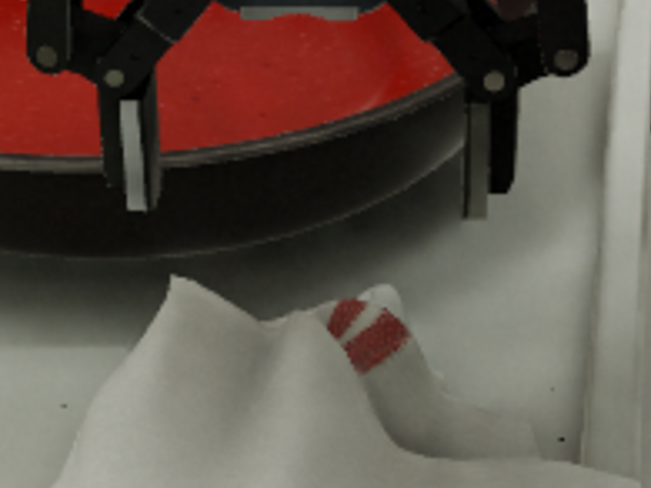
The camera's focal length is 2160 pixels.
Input: How far away does point (105,35) sit from the point where this was shot (m)? Answer in a sentence.
Output: The distance between the lens and point (105,35) is 0.579 m.
Input: Depth to point (505,165), please. (in m) Answer in a sentence.
Output: Point (505,165) sits 0.588 m from the camera.
Input: What is the distance between the camera and point (342,55) (m)? Answer in a sentence.
Output: The distance from the camera to point (342,55) is 0.830 m.
Input: Depth of point (368,312) from the viewer (m)? Answer in a sentence.
Output: The distance between the lens and point (368,312) is 0.612 m.
Input: Quick one: depth of point (25,275) (m)? Answer in a sentence.
Output: Point (25,275) appears at a camera distance of 0.719 m.
